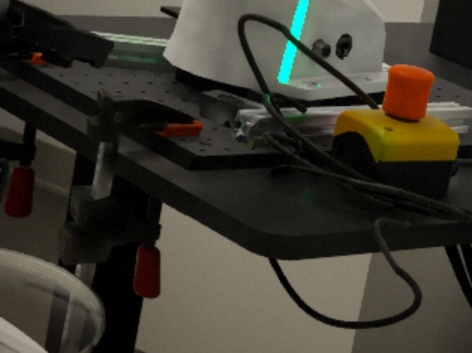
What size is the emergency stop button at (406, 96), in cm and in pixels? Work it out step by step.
Actual span ~ 4.4 cm
Opposite edges: (402, 117), (413, 65)
Apparent span = sqrt((413 - 402)**2 + (117 - 65)**2) = 53 px
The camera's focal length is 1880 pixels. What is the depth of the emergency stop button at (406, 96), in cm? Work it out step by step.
Distance from the camera = focal length * actual span / apparent span = 1880 * 4.4 / 53 = 156.1 cm
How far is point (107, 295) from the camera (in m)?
1.612
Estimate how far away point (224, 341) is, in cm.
319.3
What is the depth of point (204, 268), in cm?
319.1
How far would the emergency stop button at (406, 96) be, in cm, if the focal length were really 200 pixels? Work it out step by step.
Distance from the camera = focal length * actual span / apparent span = 200 * 4.4 / 53 = 16.6 cm
